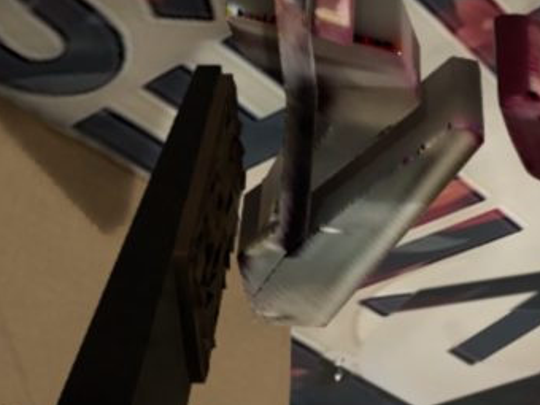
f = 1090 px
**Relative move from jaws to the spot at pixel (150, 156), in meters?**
Left: 0.06 meters, down: 0.05 meters, forward: 0.05 meters

